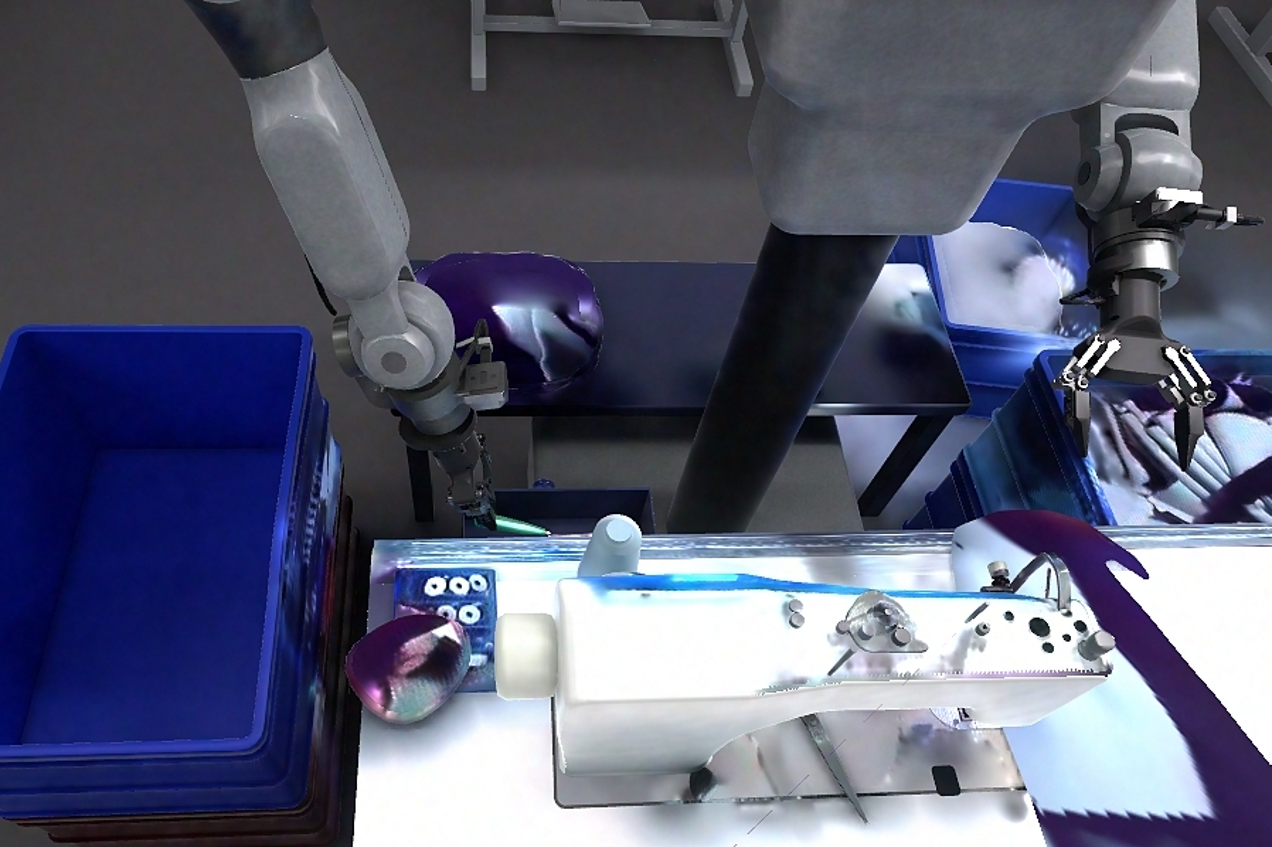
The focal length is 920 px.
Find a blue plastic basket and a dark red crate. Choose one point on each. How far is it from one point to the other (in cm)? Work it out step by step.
Blue plastic basket: pixel (140, 667), depth ≈ 131.6 cm
Dark red crate: pixel (206, 834), depth ≈ 136.0 cm
Difference in the image plane ≈ 26.9 cm
Depth difference = 136.0 - 131.6 = 4.4 cm
Distance = √(difference in the image plane² + depth difference²) = √(26.9² + 4.4²) = 27.3 cm
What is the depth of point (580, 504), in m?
1.130
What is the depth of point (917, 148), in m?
0.797
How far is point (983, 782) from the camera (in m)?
0.895
